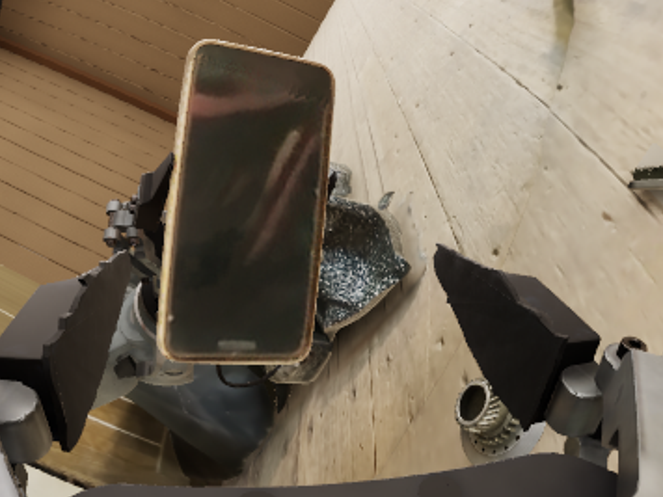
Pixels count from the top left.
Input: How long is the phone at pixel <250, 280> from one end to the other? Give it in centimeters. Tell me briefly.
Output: I make the phone at pixel <250, 280> about 15.4 cm.
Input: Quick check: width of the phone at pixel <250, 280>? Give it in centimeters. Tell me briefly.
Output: 7.7 cm, roughly.
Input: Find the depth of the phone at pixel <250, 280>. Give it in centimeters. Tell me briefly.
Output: Around 22.1 cm.
